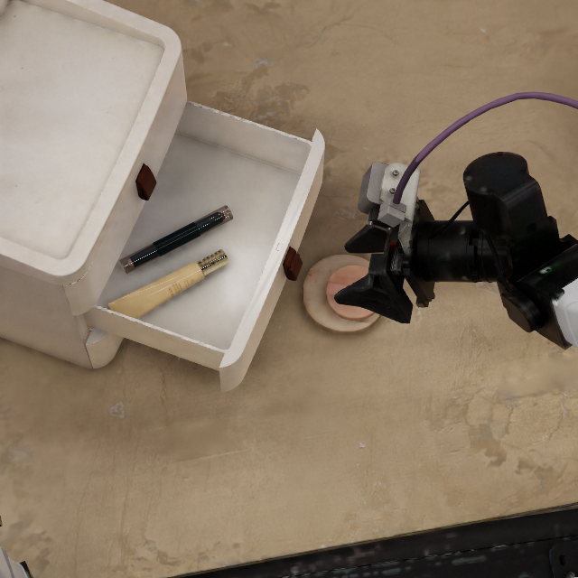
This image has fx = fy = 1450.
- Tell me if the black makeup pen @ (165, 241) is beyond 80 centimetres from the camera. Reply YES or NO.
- YES.
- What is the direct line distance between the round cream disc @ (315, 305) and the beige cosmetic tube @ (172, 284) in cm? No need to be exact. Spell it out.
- Seventeen centimetres.
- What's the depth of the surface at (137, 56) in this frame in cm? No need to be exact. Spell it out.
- One hundred thirty-eight centimetres.
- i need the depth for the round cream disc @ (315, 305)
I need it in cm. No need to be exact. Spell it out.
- One hundred fifty-three centimetres.
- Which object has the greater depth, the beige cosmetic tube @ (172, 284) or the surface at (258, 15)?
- The surface at (258, 15).
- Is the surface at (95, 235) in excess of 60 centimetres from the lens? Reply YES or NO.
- YES.
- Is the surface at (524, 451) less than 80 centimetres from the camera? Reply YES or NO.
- NO.
